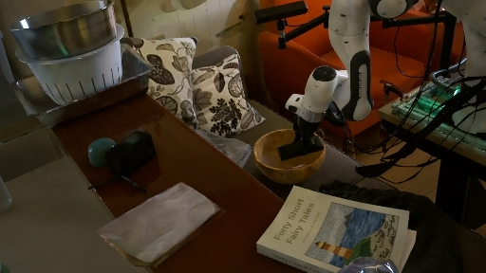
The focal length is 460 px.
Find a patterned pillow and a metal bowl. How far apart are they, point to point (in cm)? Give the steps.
Patterned pillow: at (215, 100), depth ≈ 208.0 cm
Metal bowl: at (90, 32), depth ≈ 103.7 cm
Difference across the image ≈ 23.0 cm
Depth difference = 208.0 - 103.7 = 104.3 cm
Total distance = √(difference across the image² + depth difference²) = √(23.0² + 104.3²) = 106.8 cm
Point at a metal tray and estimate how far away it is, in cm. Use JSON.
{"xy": [140, 70], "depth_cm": 122.6}
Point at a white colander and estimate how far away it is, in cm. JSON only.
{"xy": [76, 81], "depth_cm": 107.4}
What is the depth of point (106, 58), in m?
1.091
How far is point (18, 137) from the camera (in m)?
1.518
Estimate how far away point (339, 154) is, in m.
1.916
